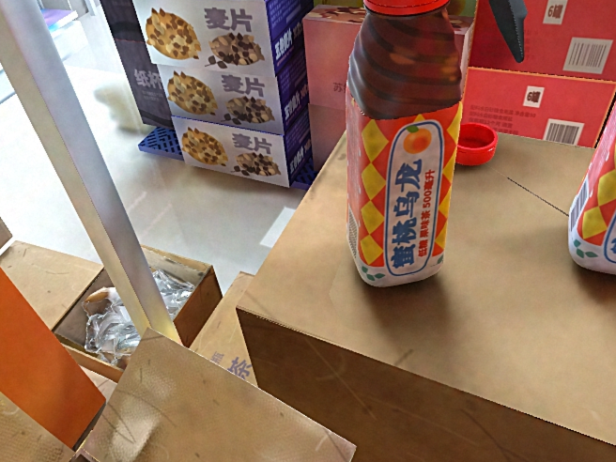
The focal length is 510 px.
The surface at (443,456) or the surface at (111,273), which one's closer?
I'd say the surface at (443,456).
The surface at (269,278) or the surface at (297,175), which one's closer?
I'd say the surface at (269,278).
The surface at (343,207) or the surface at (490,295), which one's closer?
I'd say the surface at (490,295).
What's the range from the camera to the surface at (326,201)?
Its depth is about 433 millimeters.
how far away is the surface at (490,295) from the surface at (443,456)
I get 124 millimeters.
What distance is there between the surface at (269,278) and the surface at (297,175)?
Estimated: 1404 millimeters.
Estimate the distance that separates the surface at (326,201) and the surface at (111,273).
Somewhere around 350 millimeters.
